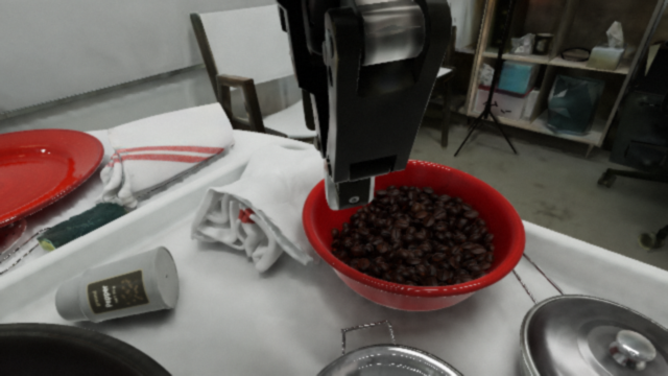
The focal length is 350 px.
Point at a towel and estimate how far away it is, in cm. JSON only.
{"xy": [179, 139], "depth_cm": 43.1}
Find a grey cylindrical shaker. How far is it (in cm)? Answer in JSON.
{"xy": [121, 279], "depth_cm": 23.7}
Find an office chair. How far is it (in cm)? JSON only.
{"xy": [609, 178], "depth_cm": 161.8}
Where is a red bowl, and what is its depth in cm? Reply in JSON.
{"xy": [391, 296], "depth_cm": 22.2}
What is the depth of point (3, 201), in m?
0.39
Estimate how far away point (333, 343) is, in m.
0.24
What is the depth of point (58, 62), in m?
1.12
